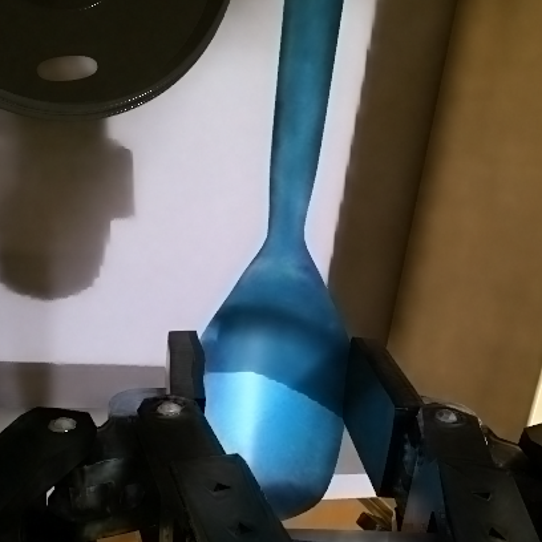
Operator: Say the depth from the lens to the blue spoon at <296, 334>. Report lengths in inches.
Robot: 6.9 inches
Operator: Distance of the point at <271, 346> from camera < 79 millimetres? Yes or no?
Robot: no
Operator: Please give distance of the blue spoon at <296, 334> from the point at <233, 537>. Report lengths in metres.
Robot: 0.091 metres
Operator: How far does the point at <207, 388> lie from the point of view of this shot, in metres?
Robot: 0.167 metres
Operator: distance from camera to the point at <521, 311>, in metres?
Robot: 0.228 metres
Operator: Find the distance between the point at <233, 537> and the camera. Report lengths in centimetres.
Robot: 8.5 centimetres
